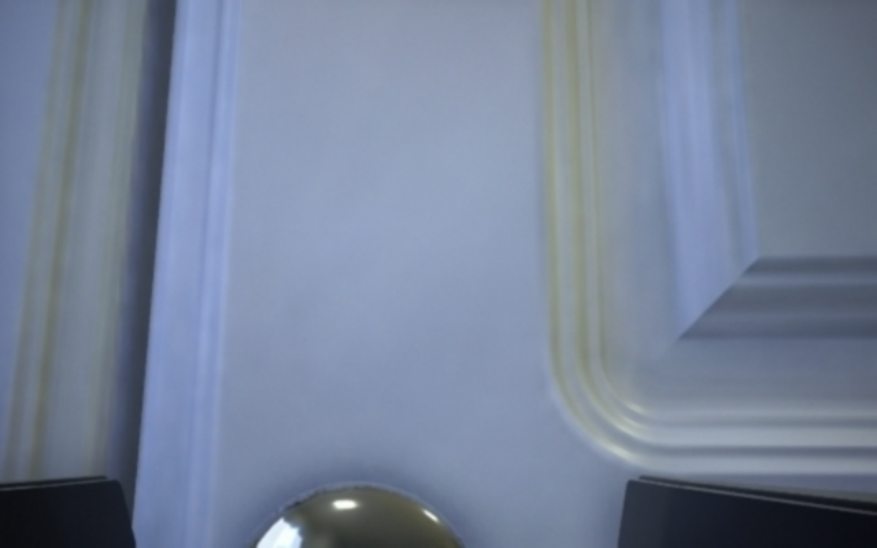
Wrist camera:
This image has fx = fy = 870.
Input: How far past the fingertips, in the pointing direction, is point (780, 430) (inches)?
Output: 0.9 inches
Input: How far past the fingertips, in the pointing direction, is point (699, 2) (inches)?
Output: 2.7 inches
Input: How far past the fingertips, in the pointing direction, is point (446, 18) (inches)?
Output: 2.6 inches
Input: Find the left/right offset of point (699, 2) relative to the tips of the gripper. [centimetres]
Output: 4.8 centimetres right
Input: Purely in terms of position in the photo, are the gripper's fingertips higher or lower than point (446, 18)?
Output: lower
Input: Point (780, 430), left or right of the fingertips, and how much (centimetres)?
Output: 5.5 centimetres right
